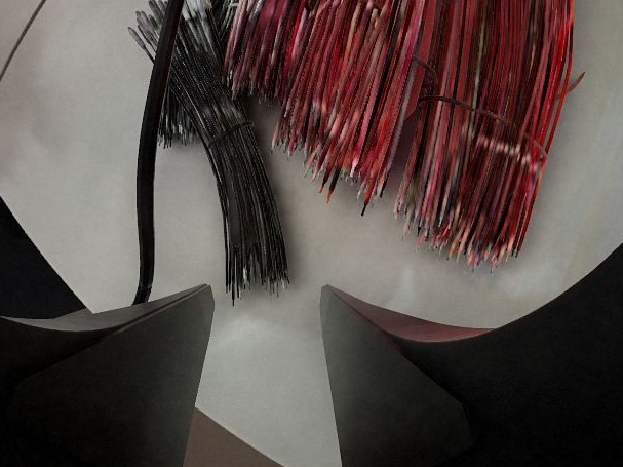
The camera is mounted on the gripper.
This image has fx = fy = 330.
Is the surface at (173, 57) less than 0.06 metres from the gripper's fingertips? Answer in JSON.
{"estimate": false}
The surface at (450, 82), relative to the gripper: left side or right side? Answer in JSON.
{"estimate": "right"}
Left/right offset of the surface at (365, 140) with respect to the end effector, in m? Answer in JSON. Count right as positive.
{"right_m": 0.032}
